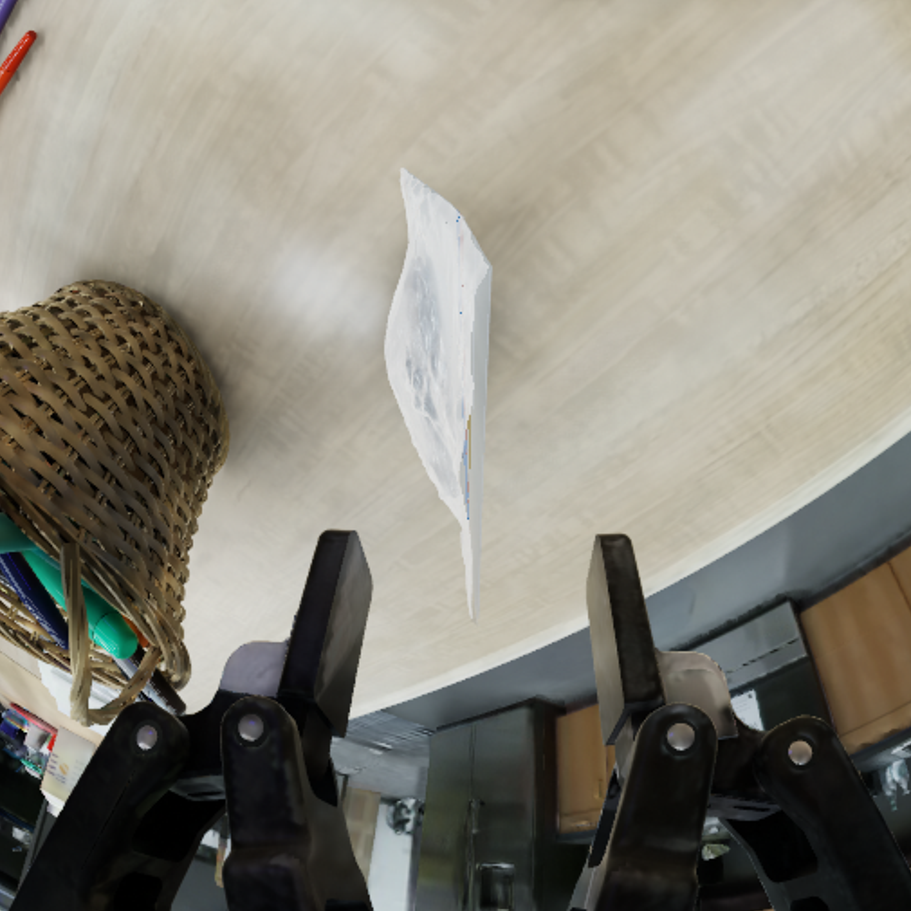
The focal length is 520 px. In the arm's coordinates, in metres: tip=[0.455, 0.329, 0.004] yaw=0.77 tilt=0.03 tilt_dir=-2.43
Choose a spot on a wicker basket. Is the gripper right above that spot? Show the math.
Wicker basket: pixel (91, 334)
Where the gripper would land: (478, 513)
Gap right in the image ≈ -0.144 m
Gap up in the image ≈ 0.023 m
Image right, in the arm's axes = (cos(yaw), sin(yaw)) = (cos(0.77), sin(0.77)) = (0.718, 0.696)
Image up, in the arm's axes = (-sin(yaw), cos(yaw)) = (-0.696, 0.718)
Move = gap right * image right + gap up * image up = -0.144 * (0.718, 0.696) + 0.023 * (-0.696, 0.718) = (-0.119, -0.084) m
New position = tip + move = (0.455, 0.329) + (-0.119, -0.084) = (0.336, 0.245) m
Distance to move = sqrt((-0.119)^2 + (-0.084)^2) = 0.146 m
Lined up (within 0.02 m)? 0.146 >= 0.02, so no
